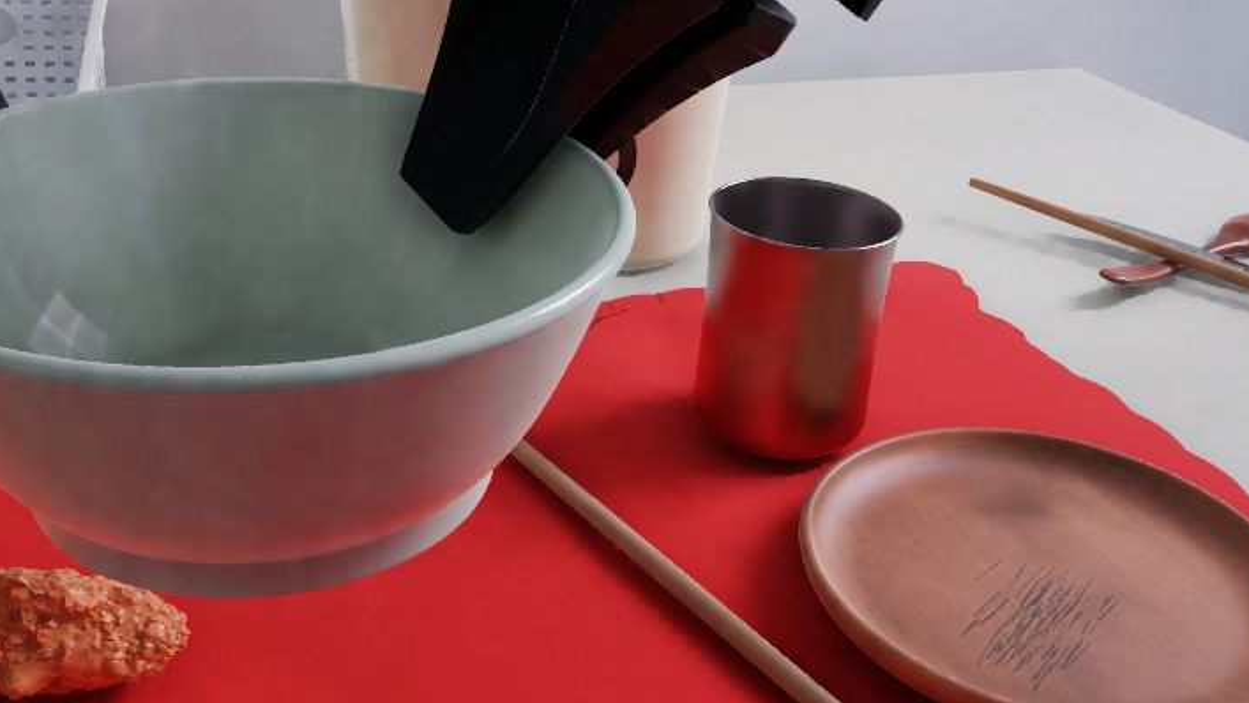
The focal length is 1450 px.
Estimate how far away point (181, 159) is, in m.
0.292
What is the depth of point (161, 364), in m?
0.282
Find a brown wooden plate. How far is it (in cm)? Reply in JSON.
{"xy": [1195, 592], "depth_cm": 43.9}
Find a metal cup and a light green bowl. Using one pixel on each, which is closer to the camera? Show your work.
Metal cup: at (809, 242), depth ≈ 52.5 cm
Light green bowl: at (181, 249), depth ≈ 29.3 cm
Comparison: 29.3 < 52.5
Closer to the camera: light green bowl
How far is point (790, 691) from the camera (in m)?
0.384
